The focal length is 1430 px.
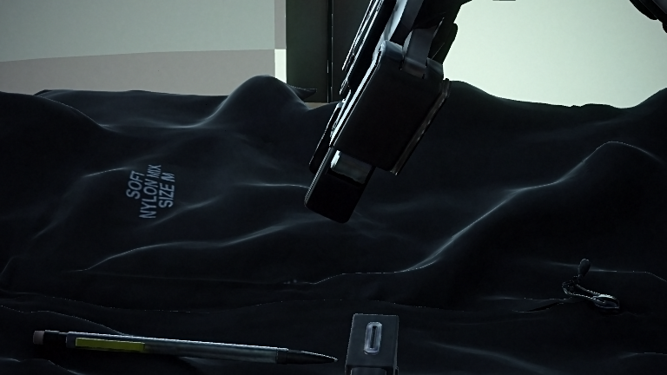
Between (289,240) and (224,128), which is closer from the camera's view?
(289,240)

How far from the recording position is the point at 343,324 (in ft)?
2.38

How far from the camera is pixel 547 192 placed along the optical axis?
32.13 inches

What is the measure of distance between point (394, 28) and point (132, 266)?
239 mm

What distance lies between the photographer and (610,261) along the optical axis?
0.80 m

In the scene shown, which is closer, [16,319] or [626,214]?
[16,319]

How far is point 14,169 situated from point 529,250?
0.30m

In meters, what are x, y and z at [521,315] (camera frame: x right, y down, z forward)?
(0.097, 0.066, 0.734)

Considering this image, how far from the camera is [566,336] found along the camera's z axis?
72.4 centimetres

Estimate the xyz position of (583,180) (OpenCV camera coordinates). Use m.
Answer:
(0.144, -0.004, 0.825)

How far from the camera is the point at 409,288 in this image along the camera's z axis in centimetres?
75.7

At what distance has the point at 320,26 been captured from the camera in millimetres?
1033

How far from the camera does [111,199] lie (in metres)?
0.81

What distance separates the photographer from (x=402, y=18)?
59.2 cm

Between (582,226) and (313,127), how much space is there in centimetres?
18.1

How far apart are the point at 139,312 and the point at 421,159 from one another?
0.21m
